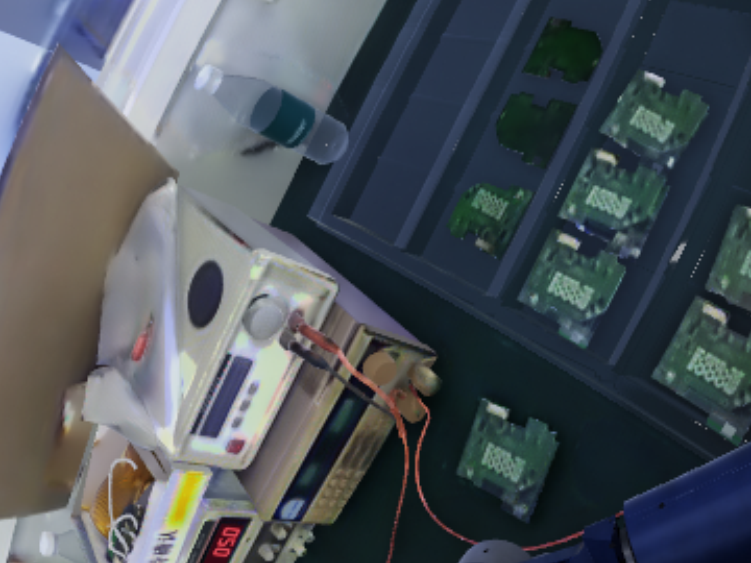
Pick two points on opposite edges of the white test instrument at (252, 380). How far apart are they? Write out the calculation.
Actual size ≈ 22.9 cm
Opposite edges: (249, 464), (259, 225)
Size in the image = √((259 − 249)² + (464 − 225)²) = 239 px
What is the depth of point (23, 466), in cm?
71.3
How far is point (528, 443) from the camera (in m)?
0.500
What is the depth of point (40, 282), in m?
0.638
